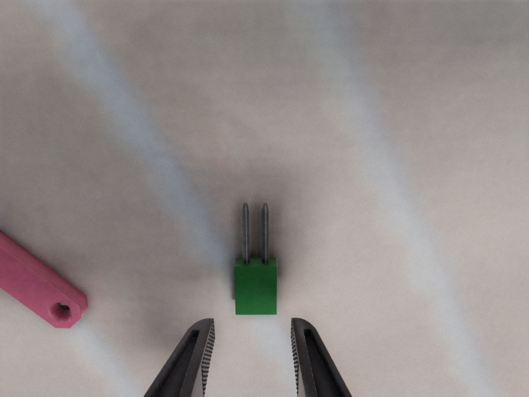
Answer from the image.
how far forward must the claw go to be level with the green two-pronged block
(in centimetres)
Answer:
2.1 cm
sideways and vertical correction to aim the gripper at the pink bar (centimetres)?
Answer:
left by 9.6 cm / up by 1.1 cm
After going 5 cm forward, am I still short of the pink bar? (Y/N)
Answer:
N
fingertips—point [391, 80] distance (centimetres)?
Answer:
10.8 cm
